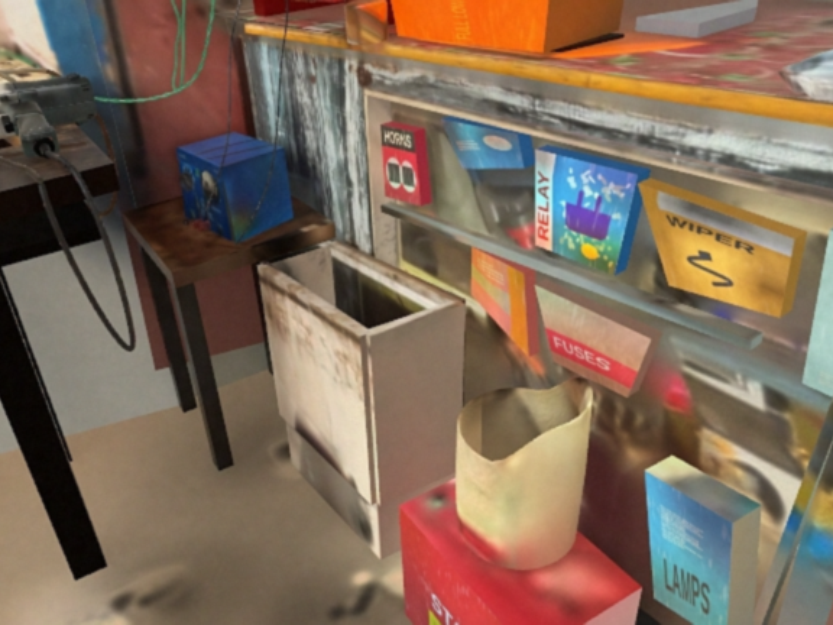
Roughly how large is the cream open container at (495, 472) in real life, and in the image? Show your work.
Actual size ≈ 23.3 cm
Edges: (518, 569), (525, 389)
Size in pixels = √((525 - 518)² + (569 - 389)²) = 180 px
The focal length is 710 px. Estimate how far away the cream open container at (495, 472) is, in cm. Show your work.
Distance = focal length × actual size / size in pixels = 710 × 23.3 / 180 = 91.9 cm
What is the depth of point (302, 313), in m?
1.135
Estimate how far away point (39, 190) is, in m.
0.892
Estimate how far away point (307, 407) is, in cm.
126.1
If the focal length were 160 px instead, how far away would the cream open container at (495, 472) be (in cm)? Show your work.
Distance = focal length × actual size / size in pixels = 160 × 23.3 / 180 = 20.7 cm
